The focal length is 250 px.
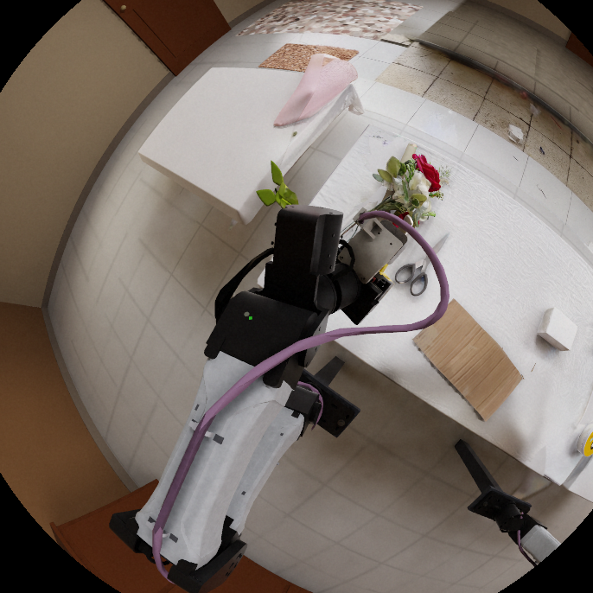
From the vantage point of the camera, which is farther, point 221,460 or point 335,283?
point 335,283

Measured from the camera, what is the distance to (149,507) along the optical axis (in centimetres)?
11.8

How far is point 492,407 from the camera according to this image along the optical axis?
0.376 m

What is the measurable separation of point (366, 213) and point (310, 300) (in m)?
0.110

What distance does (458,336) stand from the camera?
16.52 inches

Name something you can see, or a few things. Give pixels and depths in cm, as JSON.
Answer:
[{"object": "scissors", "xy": [425, 263], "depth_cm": 45.3}, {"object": "white block", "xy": [552, 333], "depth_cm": 32.1}, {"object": "brown rectangular sheet", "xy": [481, 359], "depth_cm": 39.2}]

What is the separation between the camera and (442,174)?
44.2 cm

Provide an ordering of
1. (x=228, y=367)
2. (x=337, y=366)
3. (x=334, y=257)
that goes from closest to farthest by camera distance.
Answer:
(x=228, y=367) → (x=334, y=257) → (x=337, y=366)

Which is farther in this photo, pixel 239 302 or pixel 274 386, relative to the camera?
pixel 239 302

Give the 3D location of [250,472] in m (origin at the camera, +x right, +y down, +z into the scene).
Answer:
(-0.056, 0.204, 0.238)

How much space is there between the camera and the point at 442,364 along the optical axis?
0.427 metres

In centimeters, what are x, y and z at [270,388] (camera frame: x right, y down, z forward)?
(-1.8, 6.2, 16.2)

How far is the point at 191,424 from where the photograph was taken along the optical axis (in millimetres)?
145

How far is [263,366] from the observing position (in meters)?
0.159

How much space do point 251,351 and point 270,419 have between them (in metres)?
0.059

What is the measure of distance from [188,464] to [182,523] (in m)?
0.054

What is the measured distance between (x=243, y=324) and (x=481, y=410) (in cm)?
51.5

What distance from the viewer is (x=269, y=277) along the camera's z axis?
0.228m
